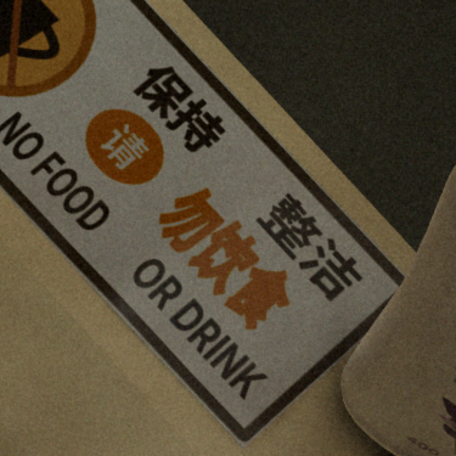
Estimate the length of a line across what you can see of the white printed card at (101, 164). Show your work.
Real size ≈ 9.9 cm
Opposite edges: (12, 249), (208, 65)
Apparent size = √((208 - 12)² + (249 - 65)²) = 269 px
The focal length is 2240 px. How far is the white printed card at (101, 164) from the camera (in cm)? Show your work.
Distance = focal length × real size / apparent size = 2240 × 9.9 / 269 = 82.4 cm
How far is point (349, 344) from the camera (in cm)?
76.4
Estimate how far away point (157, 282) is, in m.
0.77
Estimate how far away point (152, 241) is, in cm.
77.2
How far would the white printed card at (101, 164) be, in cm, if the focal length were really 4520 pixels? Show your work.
Distance = focal length × real size / apparent size = 4520 × 9.9 / 269 = 166.3 cm
